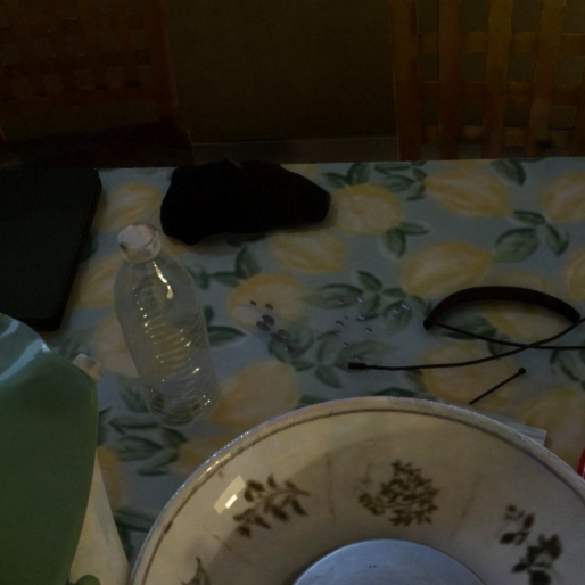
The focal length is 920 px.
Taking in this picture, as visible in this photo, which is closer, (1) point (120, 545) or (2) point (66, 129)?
(1) point (120, 545)

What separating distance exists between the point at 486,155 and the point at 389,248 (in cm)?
39.4

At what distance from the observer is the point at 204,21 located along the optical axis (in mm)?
1810

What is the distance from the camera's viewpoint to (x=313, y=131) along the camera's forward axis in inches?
78.55

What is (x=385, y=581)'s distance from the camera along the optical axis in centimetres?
61.2

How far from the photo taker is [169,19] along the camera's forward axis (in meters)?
1.811

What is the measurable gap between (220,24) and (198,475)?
4.426 feet

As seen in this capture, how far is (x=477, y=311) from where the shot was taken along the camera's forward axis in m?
0.819

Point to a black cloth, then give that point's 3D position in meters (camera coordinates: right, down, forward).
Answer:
[227, 203], at (-0.064, -0.088, 0.900)

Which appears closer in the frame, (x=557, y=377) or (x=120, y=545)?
(x=120, y=545)

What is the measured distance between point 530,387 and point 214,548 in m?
0.295

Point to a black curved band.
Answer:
[464,296]

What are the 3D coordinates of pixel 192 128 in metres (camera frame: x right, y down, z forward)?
(-0.218, -0.359, 2.001)

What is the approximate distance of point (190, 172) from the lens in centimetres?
90.7

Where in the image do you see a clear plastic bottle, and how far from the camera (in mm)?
(176, 365), 690 mm

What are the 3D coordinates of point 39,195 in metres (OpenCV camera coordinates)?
(-0.261, -0.100, 0.939)

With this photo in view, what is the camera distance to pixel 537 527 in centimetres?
63.5

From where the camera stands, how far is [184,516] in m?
0.629

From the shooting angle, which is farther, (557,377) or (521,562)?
(557,377)

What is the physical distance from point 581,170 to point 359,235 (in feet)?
0.788
